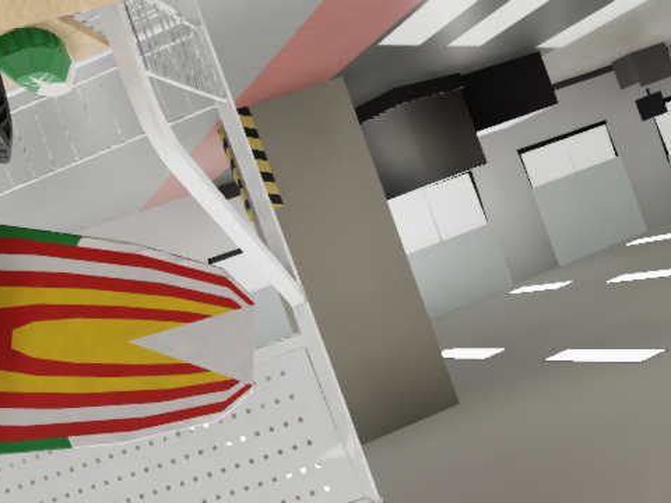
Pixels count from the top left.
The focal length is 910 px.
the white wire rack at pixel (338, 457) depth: 89.8 centimeters
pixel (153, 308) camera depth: 21.0 centimeters
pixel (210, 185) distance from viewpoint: 71.4 centimeters
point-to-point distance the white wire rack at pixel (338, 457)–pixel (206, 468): 13.7 centimeters
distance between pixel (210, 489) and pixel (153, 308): 75.0 centimeters
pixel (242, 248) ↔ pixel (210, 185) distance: 8.9 centimeters
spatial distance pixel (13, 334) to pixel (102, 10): 49.1 centimeters
